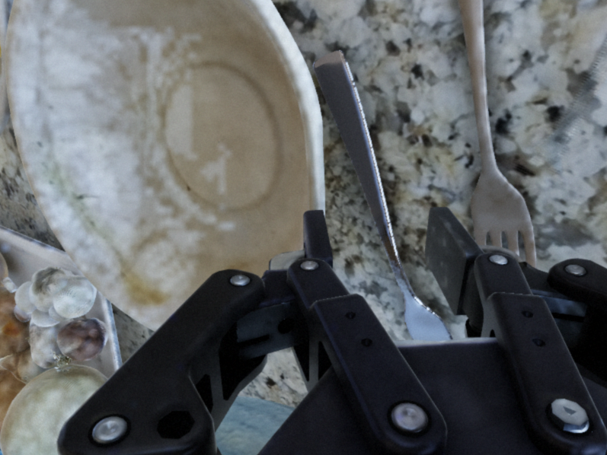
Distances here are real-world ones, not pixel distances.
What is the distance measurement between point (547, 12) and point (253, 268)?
7.35 inches

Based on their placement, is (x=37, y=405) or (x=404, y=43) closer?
(x=404, y=43)

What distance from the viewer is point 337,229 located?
257 millimetres

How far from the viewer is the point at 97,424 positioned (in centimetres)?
7.8

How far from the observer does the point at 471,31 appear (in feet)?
0.578

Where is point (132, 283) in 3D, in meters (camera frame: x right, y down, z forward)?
(-0.101, 0.033, 0.280)

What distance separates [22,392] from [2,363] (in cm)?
5.4

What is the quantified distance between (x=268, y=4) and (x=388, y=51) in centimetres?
6.5

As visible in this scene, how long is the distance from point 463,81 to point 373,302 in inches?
5.12

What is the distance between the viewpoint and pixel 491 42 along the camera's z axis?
18.1cm

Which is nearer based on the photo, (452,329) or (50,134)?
(452,329)

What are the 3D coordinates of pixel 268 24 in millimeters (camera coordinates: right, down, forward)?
(-12, -73, 164)

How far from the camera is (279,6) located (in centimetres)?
22.2

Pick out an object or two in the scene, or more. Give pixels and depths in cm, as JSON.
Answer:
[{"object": "silver fork", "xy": [487, 198], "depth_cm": 20.2}, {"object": "garlic bulb", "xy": [49, 284], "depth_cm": 34.9}, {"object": "shallot", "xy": [85, 338], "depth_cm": 38.7}]

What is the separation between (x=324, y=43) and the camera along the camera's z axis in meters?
0.218

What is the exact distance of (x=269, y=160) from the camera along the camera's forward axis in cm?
25.7

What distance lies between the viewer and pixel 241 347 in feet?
0.393

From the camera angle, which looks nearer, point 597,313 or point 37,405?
point 597,313
